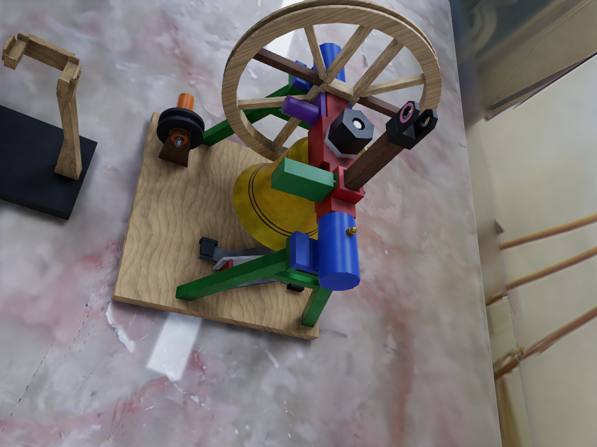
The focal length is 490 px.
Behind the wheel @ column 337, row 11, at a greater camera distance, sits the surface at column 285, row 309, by 0.116 metres.
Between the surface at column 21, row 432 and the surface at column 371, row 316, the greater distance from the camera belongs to the surface at column 371, row 316.
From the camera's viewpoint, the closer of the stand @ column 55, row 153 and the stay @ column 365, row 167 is the stay.
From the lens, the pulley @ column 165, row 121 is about 0.409 metres away.
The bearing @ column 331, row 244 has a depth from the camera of 0.312 metres.
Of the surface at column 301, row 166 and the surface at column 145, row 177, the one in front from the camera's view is the surface at column 301, row 166.
